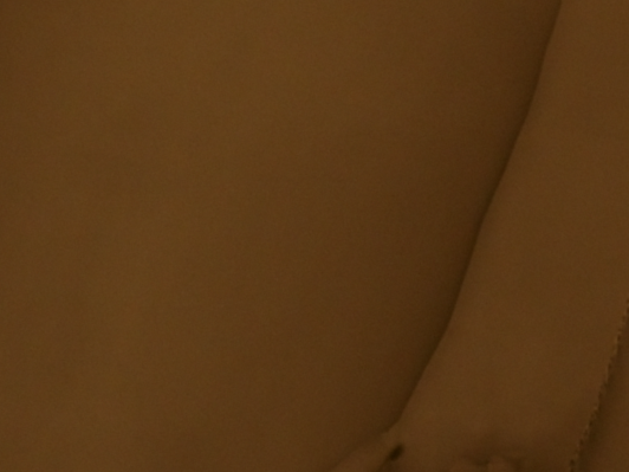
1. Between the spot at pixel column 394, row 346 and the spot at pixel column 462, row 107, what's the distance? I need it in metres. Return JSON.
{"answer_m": 0.020}
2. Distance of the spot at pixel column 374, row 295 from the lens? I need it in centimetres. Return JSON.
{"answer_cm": 6.7}
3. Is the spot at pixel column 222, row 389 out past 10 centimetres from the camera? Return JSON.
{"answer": false}
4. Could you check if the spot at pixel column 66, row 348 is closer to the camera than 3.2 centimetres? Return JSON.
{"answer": false}
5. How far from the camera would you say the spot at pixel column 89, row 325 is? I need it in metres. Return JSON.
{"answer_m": 0.063}
